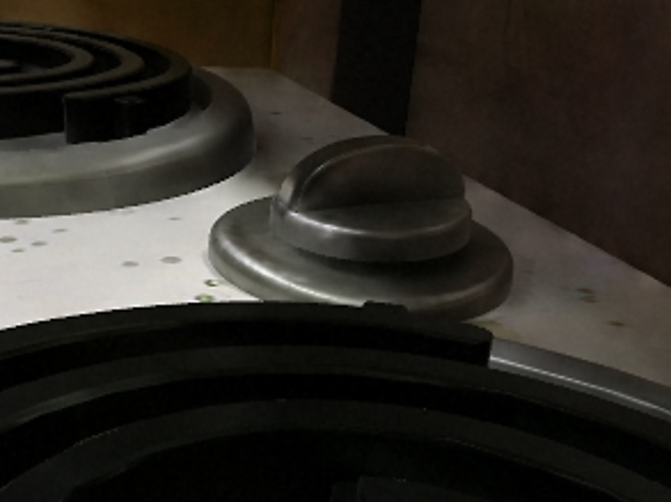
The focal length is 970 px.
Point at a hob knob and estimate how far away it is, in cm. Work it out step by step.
Position in the image: (344, 177)
Edges: (272, 198), (464, 198)
Size in pixels = 464 - 272 = 192 px
True size ≈ 3.4 cm
Distance = focal length · true size / size in pixels = 970 · 3.4 / 192 = 17.2 cm
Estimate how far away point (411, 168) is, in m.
0.16
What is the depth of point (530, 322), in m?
0.15
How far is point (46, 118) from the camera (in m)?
0.20
